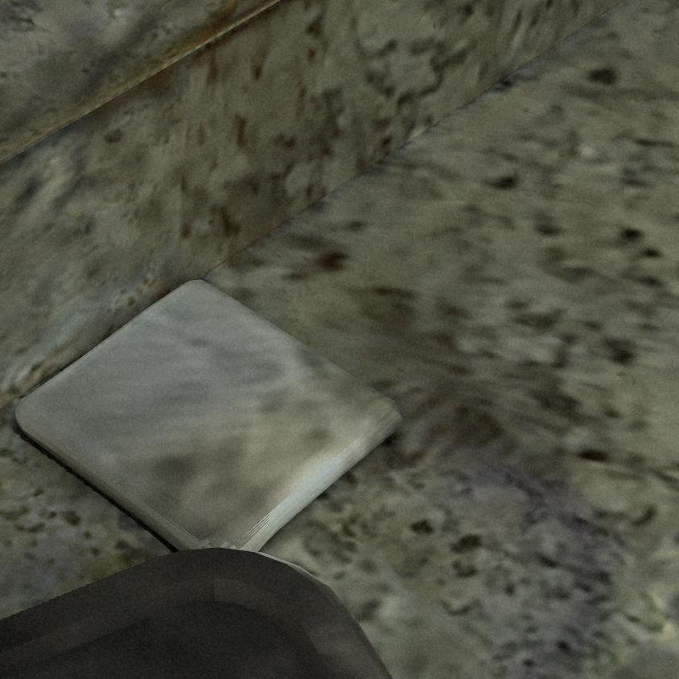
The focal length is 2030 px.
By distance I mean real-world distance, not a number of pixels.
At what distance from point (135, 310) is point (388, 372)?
75mm

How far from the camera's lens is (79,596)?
423mm

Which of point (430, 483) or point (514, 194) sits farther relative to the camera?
point (514, 194)

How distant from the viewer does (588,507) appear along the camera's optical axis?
522mm

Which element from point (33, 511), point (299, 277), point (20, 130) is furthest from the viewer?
point (299, 277)

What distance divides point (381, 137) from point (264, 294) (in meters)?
0.067

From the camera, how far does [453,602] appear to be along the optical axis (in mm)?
503

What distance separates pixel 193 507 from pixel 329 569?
3.8 cm

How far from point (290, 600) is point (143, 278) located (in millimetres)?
171

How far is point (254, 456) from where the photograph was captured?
52.4cm

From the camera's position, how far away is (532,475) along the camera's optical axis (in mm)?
531

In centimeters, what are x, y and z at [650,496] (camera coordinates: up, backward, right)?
(-4.0, -52.4, 8.0)

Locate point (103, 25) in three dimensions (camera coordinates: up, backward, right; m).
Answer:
(0.077, -0.494, -0.058)

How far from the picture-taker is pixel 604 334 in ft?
1.853

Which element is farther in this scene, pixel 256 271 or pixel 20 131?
pixel 256 271

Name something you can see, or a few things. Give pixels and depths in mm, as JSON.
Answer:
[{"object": "small white rectangular packet", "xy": [234, 401], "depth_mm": 537}]

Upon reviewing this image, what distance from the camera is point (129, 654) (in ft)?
1.370

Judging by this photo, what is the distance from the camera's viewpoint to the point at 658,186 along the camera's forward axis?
1.990 feet
